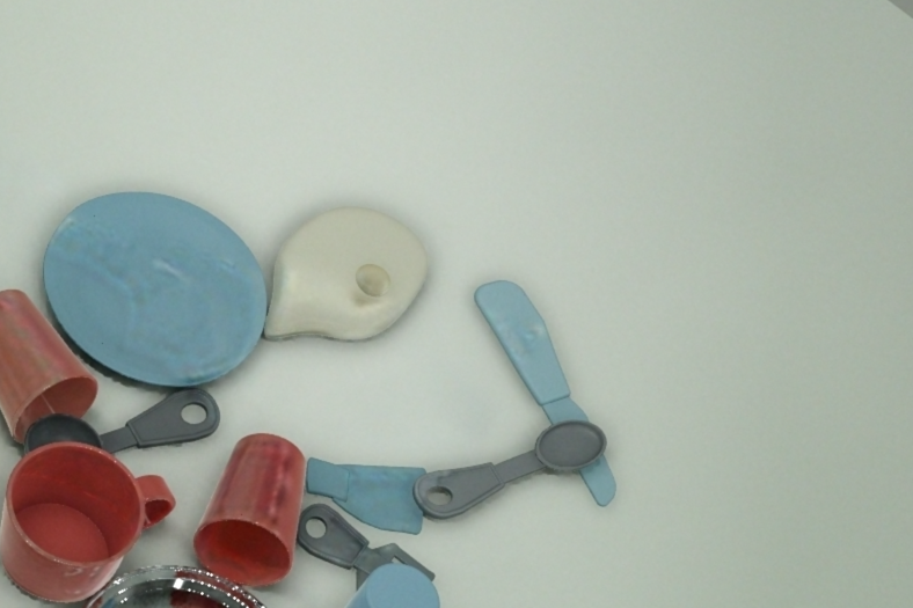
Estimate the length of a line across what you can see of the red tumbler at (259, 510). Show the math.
True size: about 3.8 cm
Edges: (214, 490), (297, 527)
Size in pixels = sqrt((297 - 214)^2 + (527 - 490)^2) = 91 px
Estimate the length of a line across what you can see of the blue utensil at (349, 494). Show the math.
True size: about 4.9 cm
Edges: (306, 490), (414, 500)
Size in pixels = sqrt((414 - 306)^2 + (500 - 490)^2) = 108 px
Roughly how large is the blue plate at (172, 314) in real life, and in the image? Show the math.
True size: about 10.0 cm
Edges: (52, 236), (258, 339)
Size in pixels = sqrt((258 - 52)^2 + (339 - 236)^2) = 230 px
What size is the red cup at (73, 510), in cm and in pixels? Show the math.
True size: about 6.5 cm
Edges: (11, 578), (119, 460)
Size in pixels = sqrt((119 - 11)^2 + (578 - 460)^2) = 160 px
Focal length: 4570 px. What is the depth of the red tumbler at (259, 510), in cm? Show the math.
Depth = focal length * true size / size in pixels = 4570 * 3.8 / 91 = 190.8 cm
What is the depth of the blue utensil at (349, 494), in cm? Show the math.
Depth = focal length * true size / size in pixels = 4570 * 4.9 / 108 = 207.3 cm
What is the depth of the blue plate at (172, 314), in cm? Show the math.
Depth = focal length * true size / size in pixels = 4570 * 10.0 / 230 = 198.7 cm
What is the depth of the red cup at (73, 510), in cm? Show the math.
Depth = focal length * true size / size in pixels = 4570 * 6.5 / 160 = 185.7 cm
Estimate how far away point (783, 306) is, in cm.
207.8
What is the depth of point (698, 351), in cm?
205.0
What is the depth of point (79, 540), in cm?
190.1
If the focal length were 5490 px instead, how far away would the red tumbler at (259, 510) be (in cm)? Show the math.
Depth = focal length * true size / size in pixels = 5490 * 3.8 / 91 = 229.3 cm
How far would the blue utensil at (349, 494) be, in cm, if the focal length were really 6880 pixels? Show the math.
Depth = focal length * true size / size in pixels = 6880 * 4.9 / 108 = 312.1 cm
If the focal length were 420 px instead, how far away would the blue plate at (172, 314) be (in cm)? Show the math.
Depth = focal length * true size / size in pixels = 420 * 10.0 / 230 = 18.3 cm
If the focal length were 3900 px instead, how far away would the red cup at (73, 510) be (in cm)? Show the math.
Depth = focal length * true size / size in pixels = 3900 * 6.5 / 160 = 158.4 cm
